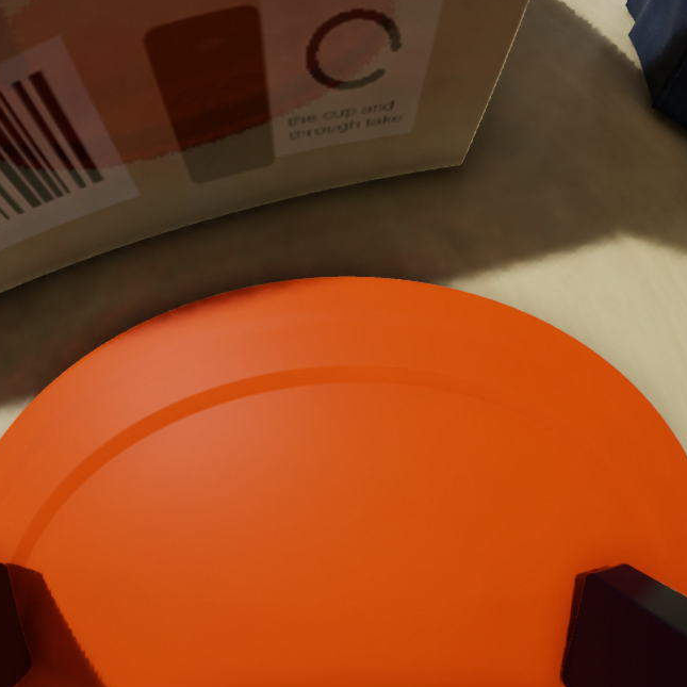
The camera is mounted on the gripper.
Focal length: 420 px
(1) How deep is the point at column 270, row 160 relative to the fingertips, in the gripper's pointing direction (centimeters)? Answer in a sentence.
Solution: Projected onto the approach axis, the distance from the fingertips to the point at column 270, row 160 comes to 0.8 centimeters.
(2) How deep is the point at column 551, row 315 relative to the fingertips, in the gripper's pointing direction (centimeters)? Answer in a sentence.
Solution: Projected onto the approach axis, the distance from the fingertips to the point at column 551, row 315 comes to 1.4 centimeters.
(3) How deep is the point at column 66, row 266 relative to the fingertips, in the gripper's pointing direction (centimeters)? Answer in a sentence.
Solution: Projected onto the approach axis, the distance from the fingertips to the point at column 66, row 266 comes to 1.8 centimeters.
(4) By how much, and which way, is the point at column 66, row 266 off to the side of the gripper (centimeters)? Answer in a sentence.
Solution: The TCP must translate sideways to align with the point at column 66, row 266, by 5.1 centimeters to the left.
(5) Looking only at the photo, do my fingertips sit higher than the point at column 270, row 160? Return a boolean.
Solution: False.
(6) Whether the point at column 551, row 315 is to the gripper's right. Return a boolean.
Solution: true
